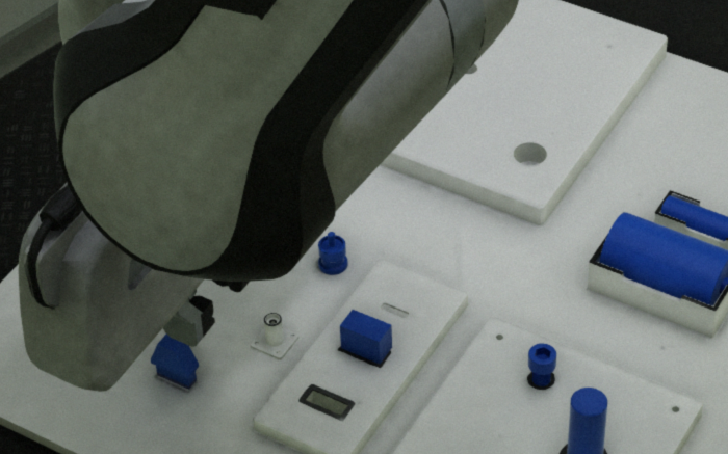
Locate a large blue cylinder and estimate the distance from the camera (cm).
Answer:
(653, 268), 94.4 cm

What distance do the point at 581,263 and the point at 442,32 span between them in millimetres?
353

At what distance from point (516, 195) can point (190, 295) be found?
0.738 ft

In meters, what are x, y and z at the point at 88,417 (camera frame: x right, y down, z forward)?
(-0.127, 0.088, 0.925)

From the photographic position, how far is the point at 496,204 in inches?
39.63

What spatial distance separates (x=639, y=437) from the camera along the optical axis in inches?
35.23

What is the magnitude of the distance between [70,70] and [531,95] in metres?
0.47

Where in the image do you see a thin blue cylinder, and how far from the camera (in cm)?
(674,206), 98.8 cm

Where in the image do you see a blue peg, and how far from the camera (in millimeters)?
(592, 421), 856 millimeters

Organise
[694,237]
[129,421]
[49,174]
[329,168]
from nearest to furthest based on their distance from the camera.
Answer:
[329,168] < [129,421] < [694,237] < [49,174]

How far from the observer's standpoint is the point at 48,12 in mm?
2238

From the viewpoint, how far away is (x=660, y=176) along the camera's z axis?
102.4 centimetres

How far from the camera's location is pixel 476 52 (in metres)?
0.68

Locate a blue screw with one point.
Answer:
[541,353]

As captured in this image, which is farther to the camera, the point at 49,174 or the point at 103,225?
the point at 49,174

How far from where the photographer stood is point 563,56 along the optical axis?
3.514ft

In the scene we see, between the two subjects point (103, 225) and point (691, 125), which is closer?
point (103, 225)

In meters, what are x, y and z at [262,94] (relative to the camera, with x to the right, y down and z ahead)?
(-0.029, -0.038, 0.570)

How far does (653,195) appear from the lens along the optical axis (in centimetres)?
101.4

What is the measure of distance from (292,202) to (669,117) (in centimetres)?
49.2

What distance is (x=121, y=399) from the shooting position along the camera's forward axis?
3.057 ft
